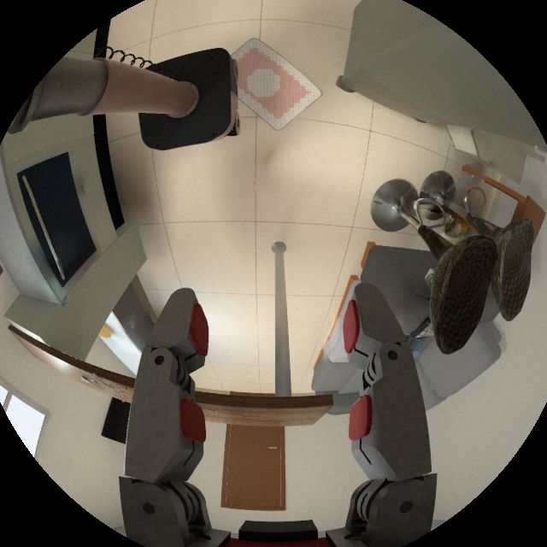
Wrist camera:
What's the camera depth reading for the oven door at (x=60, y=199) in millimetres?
572
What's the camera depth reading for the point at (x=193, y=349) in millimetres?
113
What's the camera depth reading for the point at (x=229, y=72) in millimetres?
597
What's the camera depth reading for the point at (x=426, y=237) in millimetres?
873
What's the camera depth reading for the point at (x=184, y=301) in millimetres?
128
